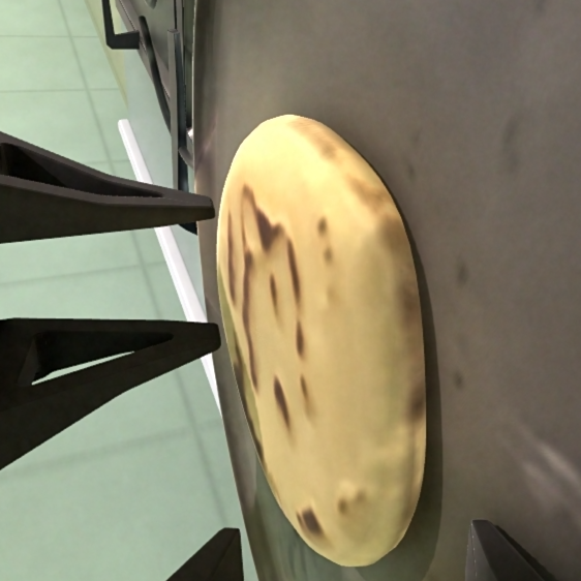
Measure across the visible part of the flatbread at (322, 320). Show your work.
True size: about 9.6 cm
Edge pixels: (293, 114), (357, 566)
Apparent size = sqrt((357 - 293)^2 + (566 - 114)^2) = 457 px
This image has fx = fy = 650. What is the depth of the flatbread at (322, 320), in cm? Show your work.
Distance = focal length * true size / apparent size = 650 * 9.6 / 457 = 13.7 cm
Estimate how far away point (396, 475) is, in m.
0.121
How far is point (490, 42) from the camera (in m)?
0.090
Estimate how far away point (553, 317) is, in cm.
8.7
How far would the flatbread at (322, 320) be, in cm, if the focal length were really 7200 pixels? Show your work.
Distance = focal length * true size / apparent size = 7200 * 9.6 / 457 = 151.2 cm
